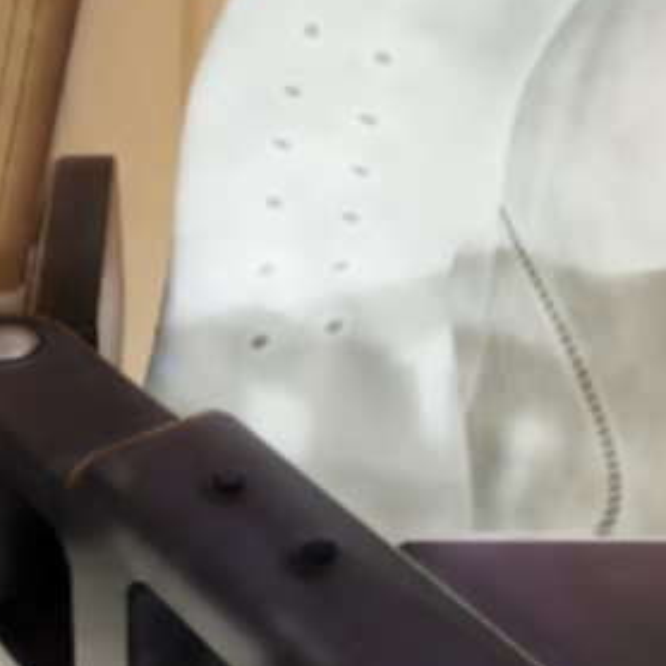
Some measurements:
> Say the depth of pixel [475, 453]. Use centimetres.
about 16.7cm
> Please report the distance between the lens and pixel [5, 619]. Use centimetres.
about 12.1cm
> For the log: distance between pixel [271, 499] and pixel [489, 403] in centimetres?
about 7.3cm
